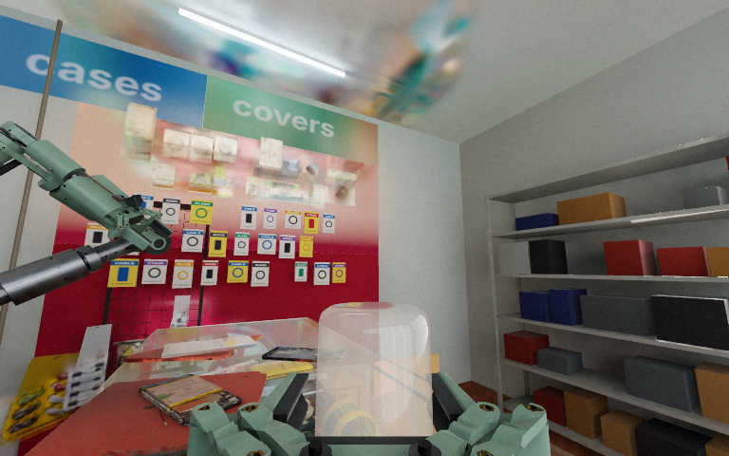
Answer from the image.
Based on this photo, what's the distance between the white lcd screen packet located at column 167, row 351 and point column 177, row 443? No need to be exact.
Between the white lcd screen packet located at column 167, row 351 and point column 177, row 443, the distance is 0.33 m.
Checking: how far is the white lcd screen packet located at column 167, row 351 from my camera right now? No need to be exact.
The white lcd screen packet located at column 167, row 351 is at a depth of 0.54 m.
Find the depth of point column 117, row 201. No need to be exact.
Point column 117, row 201 is at a depth of 0.62 m.
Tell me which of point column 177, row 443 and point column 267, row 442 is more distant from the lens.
Given point column 177, row 443 and point column 267, row 442, the farther one from the lens is point column 177, row 443.
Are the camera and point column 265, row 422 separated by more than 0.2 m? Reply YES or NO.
NO
